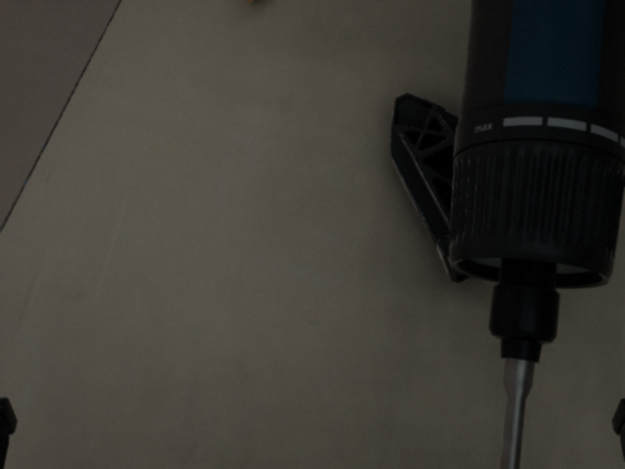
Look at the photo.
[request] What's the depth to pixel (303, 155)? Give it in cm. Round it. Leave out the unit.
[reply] 30
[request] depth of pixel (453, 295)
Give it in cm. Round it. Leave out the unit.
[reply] 24
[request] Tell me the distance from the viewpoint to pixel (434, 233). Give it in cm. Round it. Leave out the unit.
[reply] 24
